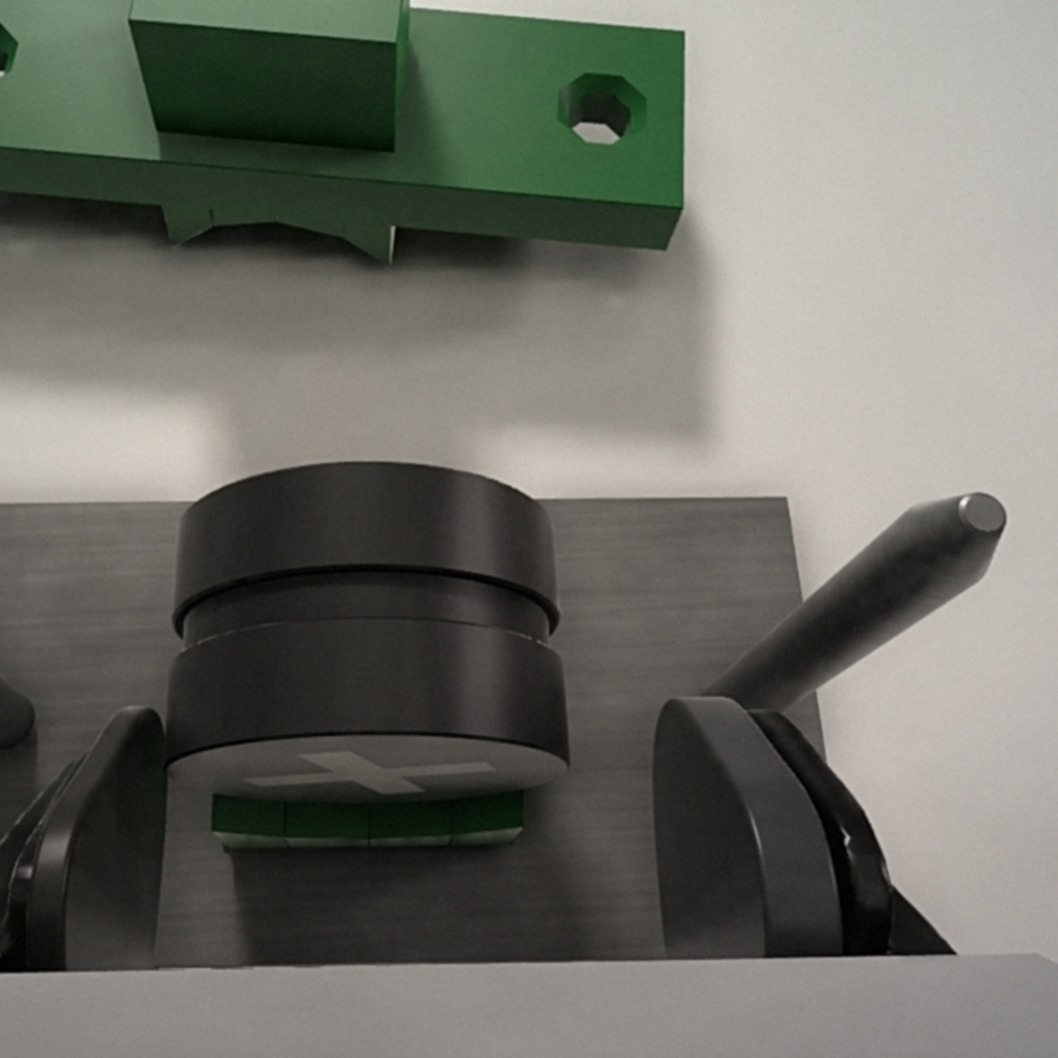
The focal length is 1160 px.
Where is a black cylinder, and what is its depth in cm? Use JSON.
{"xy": [320, 636], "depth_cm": 11.9}
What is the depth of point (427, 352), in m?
0.207
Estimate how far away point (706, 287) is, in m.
0.213
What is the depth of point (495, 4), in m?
0.237
